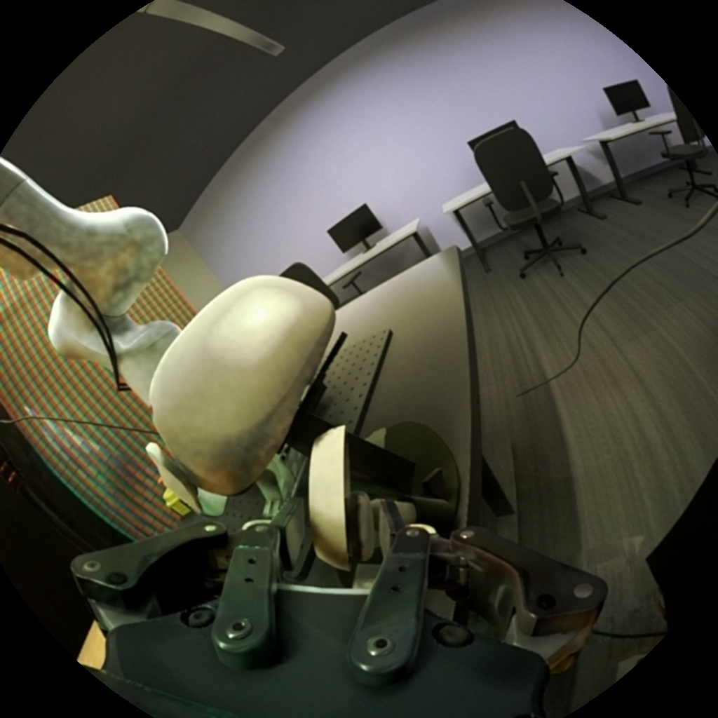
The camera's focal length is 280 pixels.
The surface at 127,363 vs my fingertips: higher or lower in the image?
higher

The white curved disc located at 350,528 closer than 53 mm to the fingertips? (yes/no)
yes

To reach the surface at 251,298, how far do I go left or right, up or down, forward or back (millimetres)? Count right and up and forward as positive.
[-62, +125, +31]

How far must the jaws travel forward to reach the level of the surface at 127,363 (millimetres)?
129

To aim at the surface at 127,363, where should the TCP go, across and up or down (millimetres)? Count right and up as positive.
[-275, +92]

